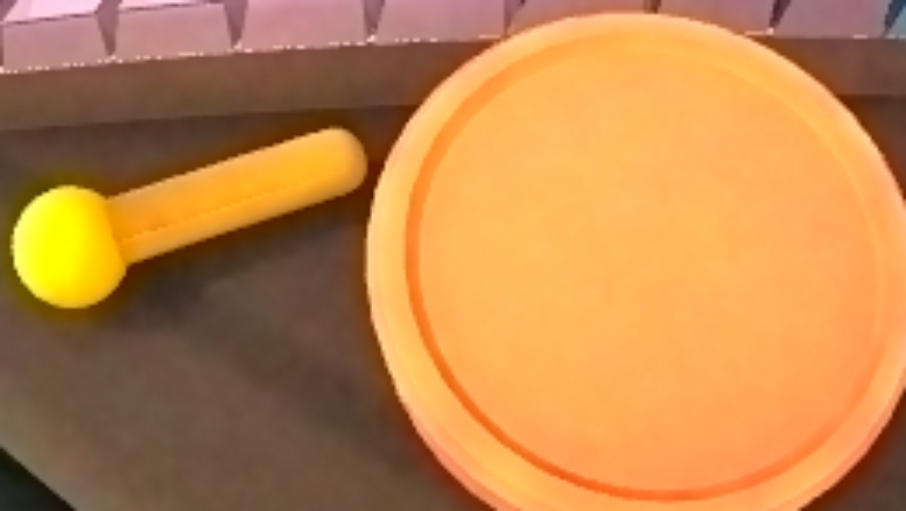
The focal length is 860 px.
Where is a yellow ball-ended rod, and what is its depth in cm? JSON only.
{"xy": [85, 260], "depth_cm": 10.8}
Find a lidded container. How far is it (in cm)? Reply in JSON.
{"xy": [648, 257], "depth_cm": 6.5}
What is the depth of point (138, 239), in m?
0.112
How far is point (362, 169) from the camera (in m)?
0.120
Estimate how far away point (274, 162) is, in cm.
11.6
